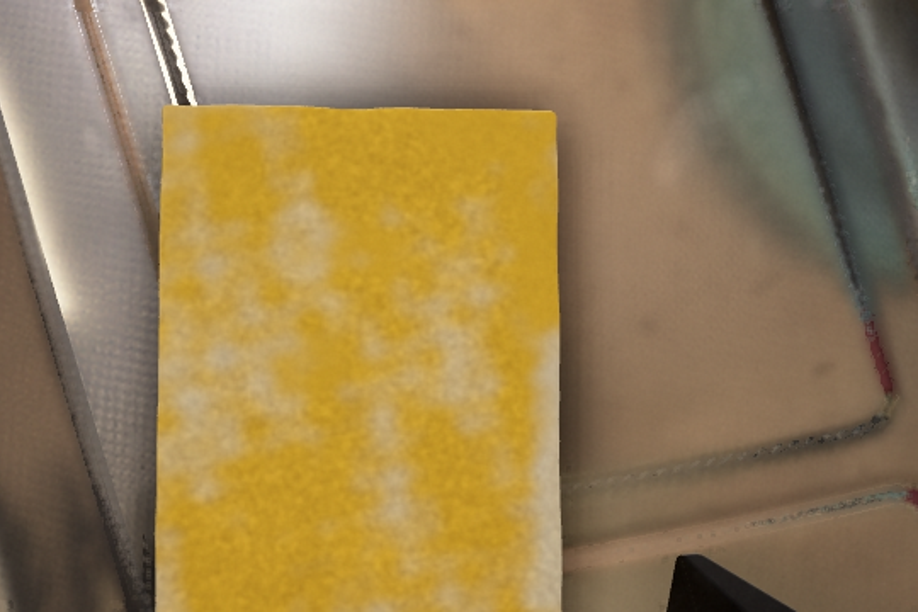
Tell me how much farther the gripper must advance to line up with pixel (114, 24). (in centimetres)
Measured along the approach axis, the fingertips are short of pixel (114, 24) by 10.8 cm.

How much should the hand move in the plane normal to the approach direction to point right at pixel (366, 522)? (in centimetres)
To center pixel (366, 522) on the tool axis, the gripper moves 0.7 cm right and 2.1 cm down.

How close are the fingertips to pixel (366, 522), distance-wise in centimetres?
The distance separating pixel (366, 522) from the fingertips is 4.8 cm.

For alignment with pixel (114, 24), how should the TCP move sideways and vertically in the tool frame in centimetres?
In the plane perpendicular to the gripper's axis, the tool must move to align with pixel (114, 24) by 4.1 cm left and 5.7 cm up.

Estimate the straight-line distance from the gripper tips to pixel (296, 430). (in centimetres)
Straight-line range from the fingertips to pixel (296, 430): 5.2 cm.

